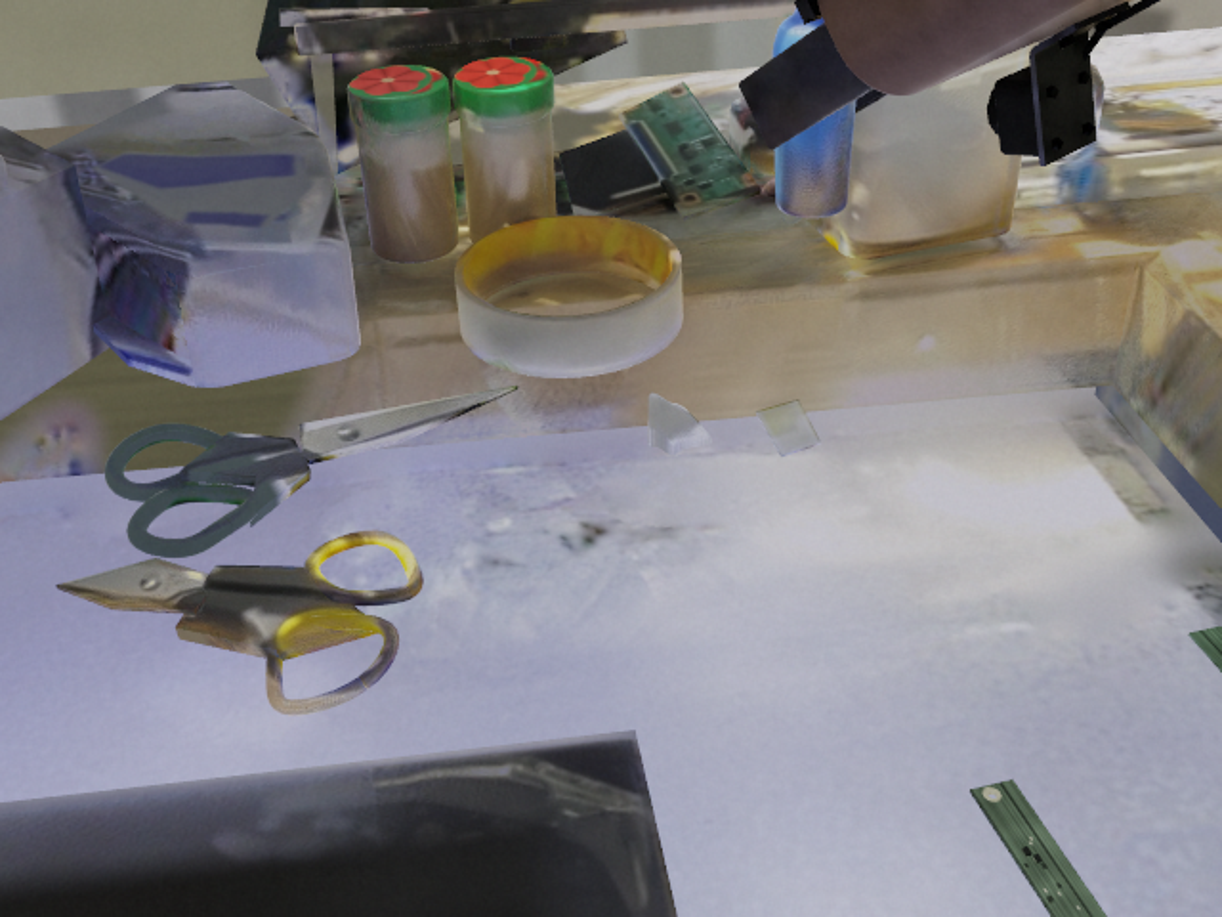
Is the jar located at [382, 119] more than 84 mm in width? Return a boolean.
false
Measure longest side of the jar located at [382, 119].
77 mm
